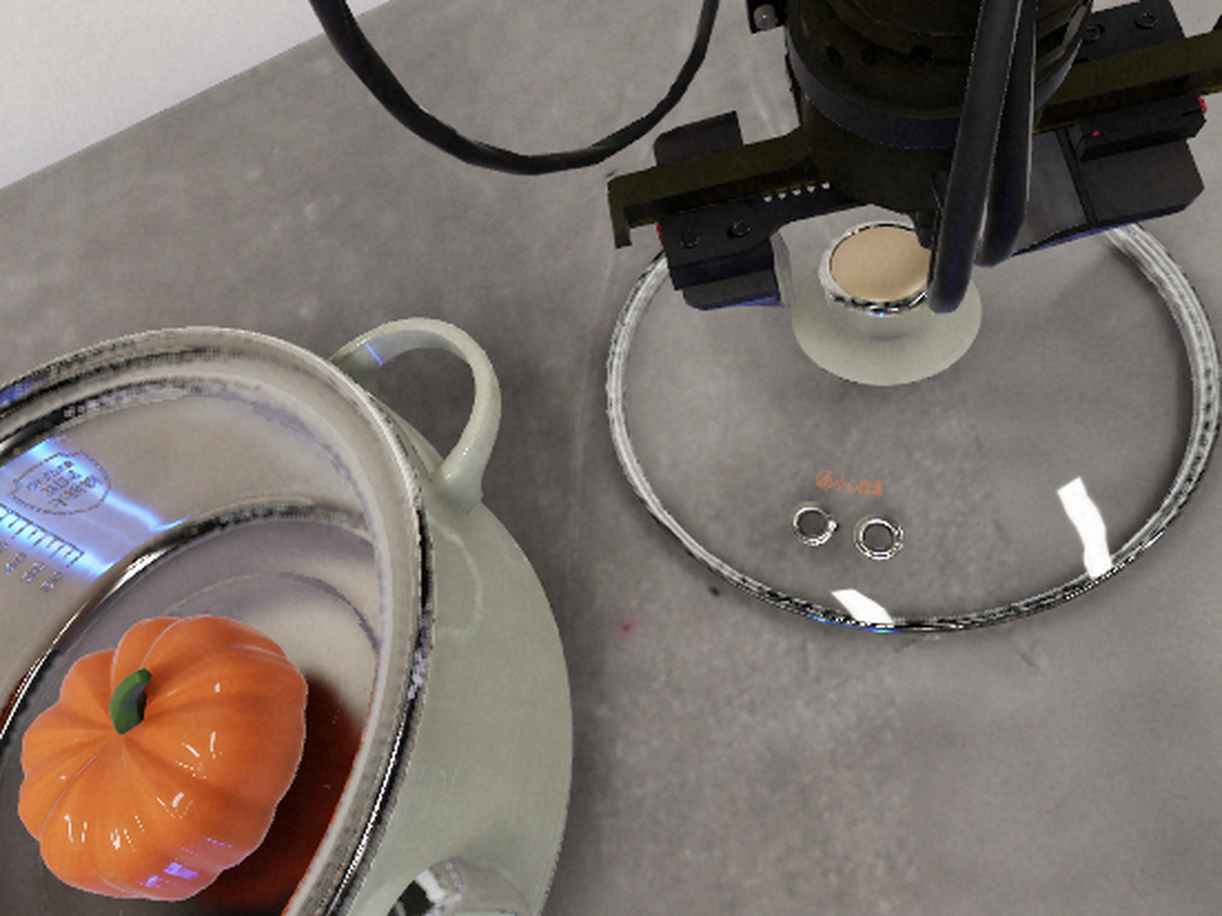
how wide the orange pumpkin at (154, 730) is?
around 78 millimetres
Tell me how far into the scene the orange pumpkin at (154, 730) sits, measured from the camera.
around 246 millimetres
